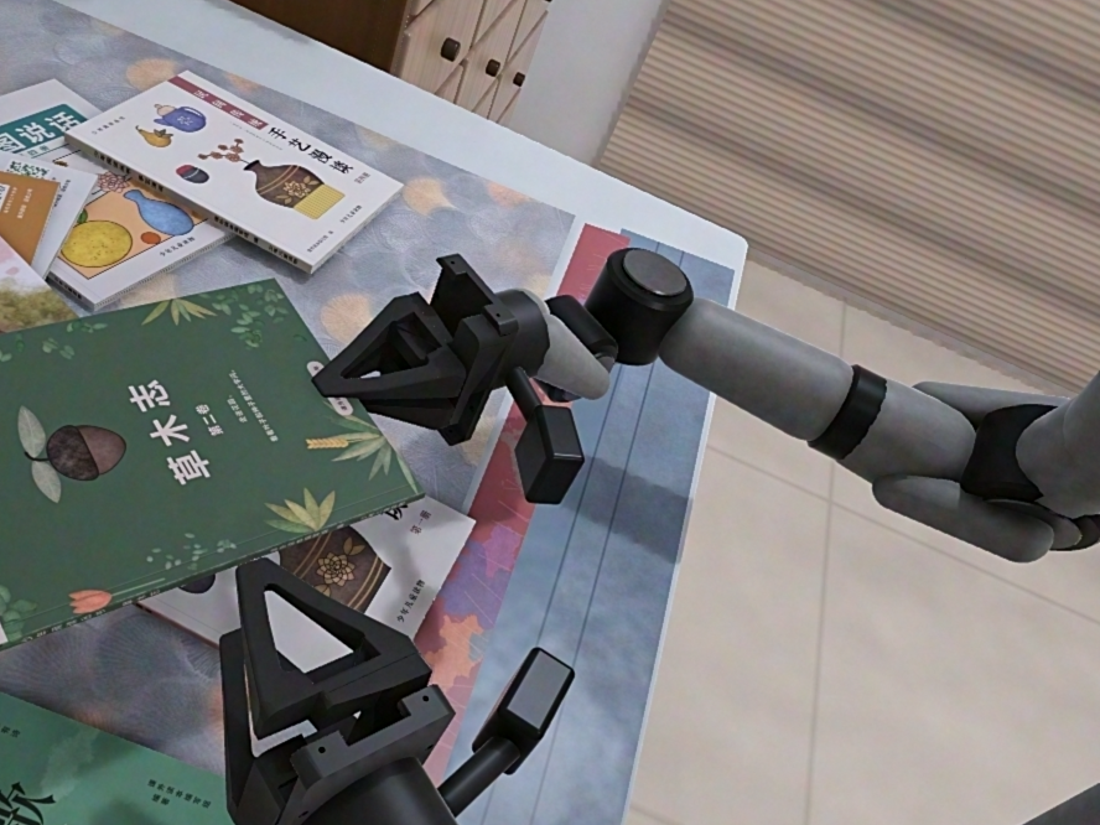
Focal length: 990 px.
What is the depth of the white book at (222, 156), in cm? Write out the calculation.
Real size: about 23.3 cm
Edge pixels: (122, 102), (359, 230)
Apparent size = sqrt((359 - 122)^2 + (230 - 102)^2) = 269 px
Depth = focal length * real size / apparent size = 990 * 23.3 / 269 = 85.8 cm
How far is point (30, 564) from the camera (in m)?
0.42
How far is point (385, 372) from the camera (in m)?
0.59
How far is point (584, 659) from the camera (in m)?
0.63
